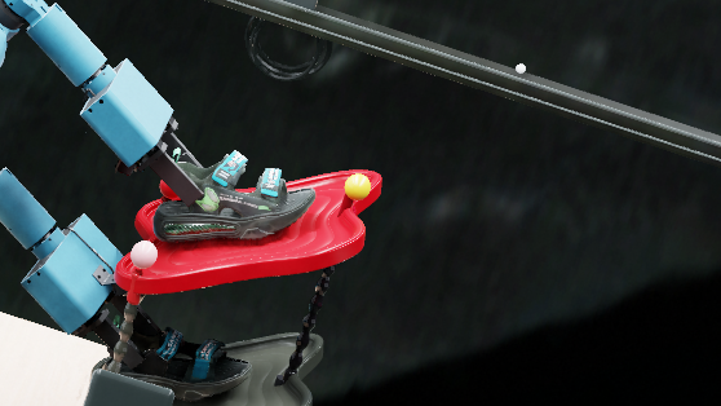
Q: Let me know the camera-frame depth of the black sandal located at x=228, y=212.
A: About 4.08 m
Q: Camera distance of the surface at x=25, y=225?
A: About 4.11 m
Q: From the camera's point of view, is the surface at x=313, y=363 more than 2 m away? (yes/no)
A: Yes
